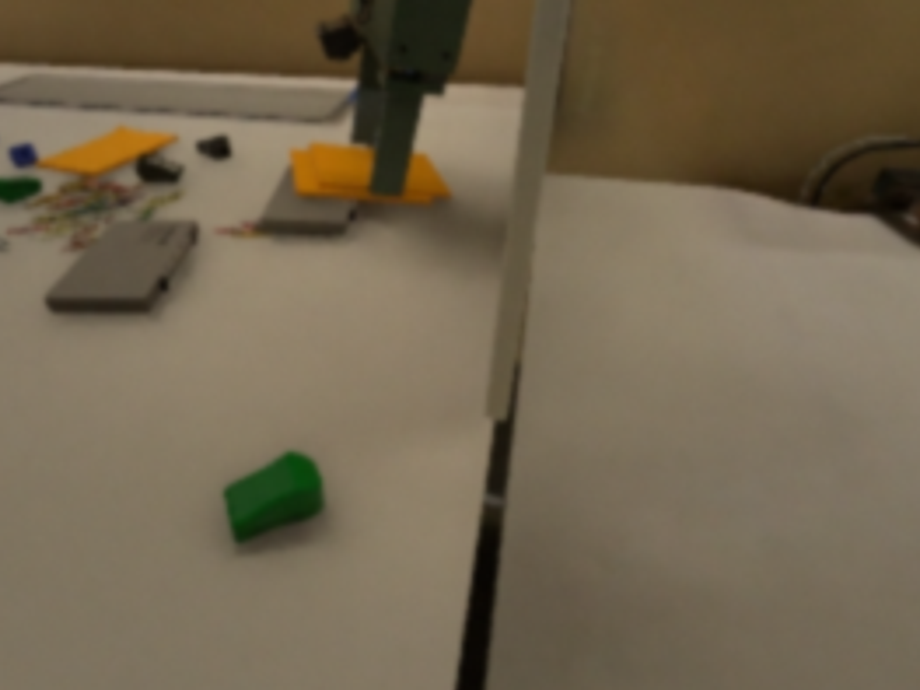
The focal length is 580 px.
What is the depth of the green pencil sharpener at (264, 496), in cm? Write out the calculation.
True size ≈ 3.4 cm
Opposite edges: (228, 510), (321, 477)
Size in the image = √((321 − 228)² + (510 − 477)²) = 99 px
Depth = focal length × true size / size in the image = 580 × 3.4 / 99 = 19.9 cm
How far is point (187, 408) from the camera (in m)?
0.263
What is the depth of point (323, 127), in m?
0.592
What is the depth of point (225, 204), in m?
0.443
